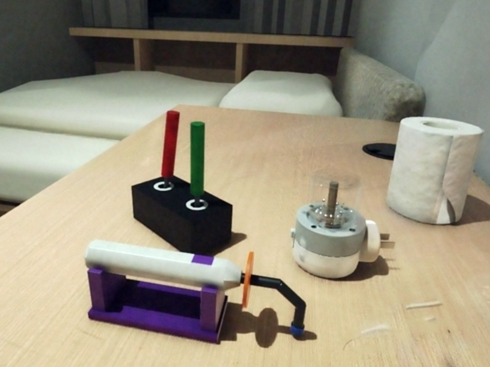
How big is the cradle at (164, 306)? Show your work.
Real size ≈ 9.3 cm
Edge pixels: (90, 292), (223, 317)
Size in the image = √((223 − 90)² + (317 − 292)²) = 135 px
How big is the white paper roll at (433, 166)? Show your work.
Real size ≈ 11.8 cm
Edge pixels: (423, 222), (443, 119)
Size in the image = √((443 − 423)² + (222 − 119)²) = 105 px
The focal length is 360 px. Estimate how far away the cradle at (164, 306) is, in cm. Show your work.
Depth = focal length × real size ÷ size in the image = 360 × 9.3 ÷ 135 = 24.8 cm
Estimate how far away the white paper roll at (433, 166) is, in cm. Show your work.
Depth = focal length × real size ÷ size in the image = 360 × 11.8 ÷ 105 = 40.5 cm
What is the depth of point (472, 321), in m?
0.262
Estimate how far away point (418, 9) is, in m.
0.898
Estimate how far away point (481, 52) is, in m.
0.555
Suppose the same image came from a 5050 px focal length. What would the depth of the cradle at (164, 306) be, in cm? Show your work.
Depth = focal length × real size ÷ size in the image = 5050 × 9.3 ÷ 135 = 347.9 cm
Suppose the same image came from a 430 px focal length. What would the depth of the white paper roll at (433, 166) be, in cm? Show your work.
Depth = focal length × real size ÷ size in the image = 430 × 11.8 ÷ 105 = 48.3 cm
